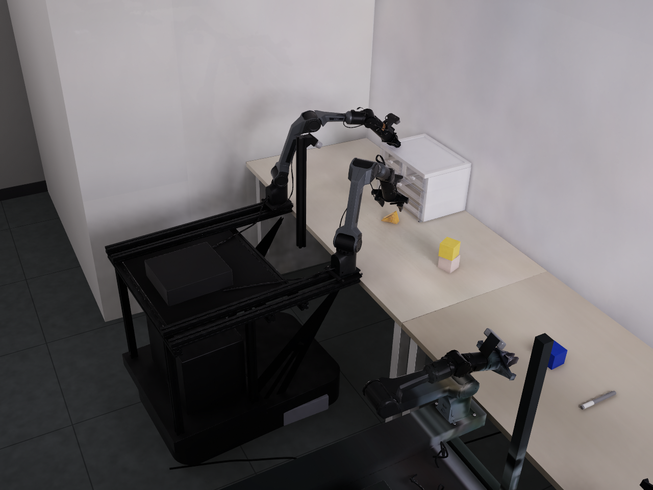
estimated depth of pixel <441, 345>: 8 feet
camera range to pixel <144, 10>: 10 feet
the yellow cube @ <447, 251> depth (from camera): 9 feet
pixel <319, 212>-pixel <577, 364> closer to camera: Pixel <577, 364>
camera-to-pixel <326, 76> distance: 12 feet
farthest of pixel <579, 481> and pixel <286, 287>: Pixel <286, 287>
